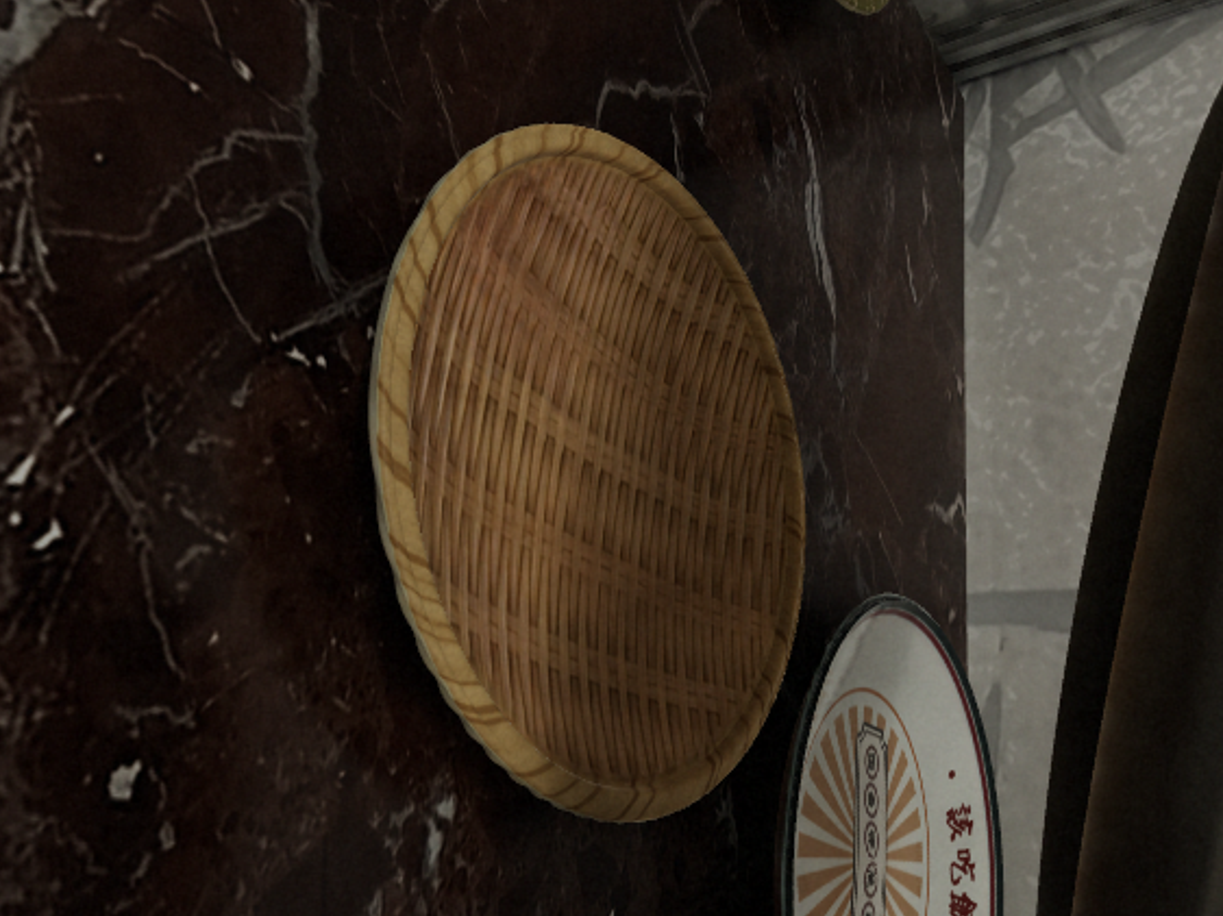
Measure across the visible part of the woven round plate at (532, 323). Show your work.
Physical size ≈ 16.9 cm
Edges: (551, 124), (623, 822)
Size in the image = √((623 - 551)² + (822 - 124)²) = 702 px
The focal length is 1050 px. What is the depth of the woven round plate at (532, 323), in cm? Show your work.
Distance from the camera = focal length · physical size / size in the image = 1050 · 16.9 / 702 = 25.3 cm
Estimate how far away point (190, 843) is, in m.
0.182
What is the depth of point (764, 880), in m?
0.341
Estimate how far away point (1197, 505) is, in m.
0.064
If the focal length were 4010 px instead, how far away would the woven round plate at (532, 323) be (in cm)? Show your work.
Distance from the camera = focal length · physical size / size in the image = 4010 · 16.9 / 702 = 96.5 cm
